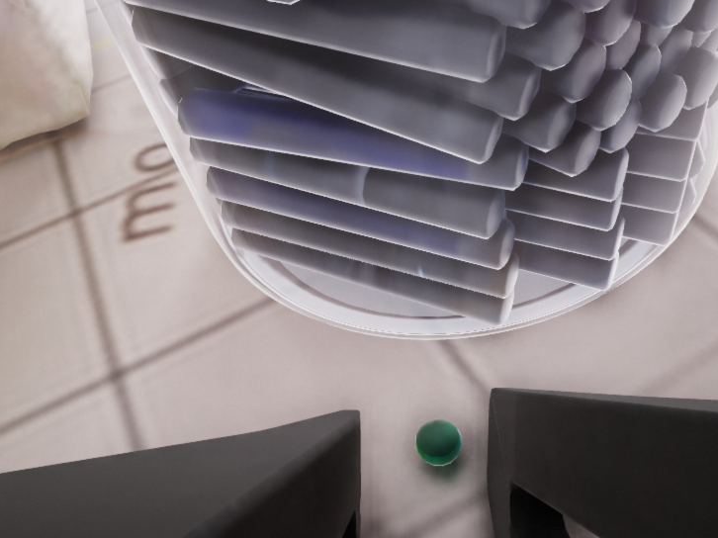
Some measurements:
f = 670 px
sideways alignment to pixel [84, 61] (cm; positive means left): +8.2
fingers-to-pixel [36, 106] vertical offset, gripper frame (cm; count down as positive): -4.6
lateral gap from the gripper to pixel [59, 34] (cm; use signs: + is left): +8.3
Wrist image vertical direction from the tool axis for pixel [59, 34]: up
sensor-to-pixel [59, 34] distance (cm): 16.1
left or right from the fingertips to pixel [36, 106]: left
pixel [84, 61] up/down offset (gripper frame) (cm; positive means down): -5.7
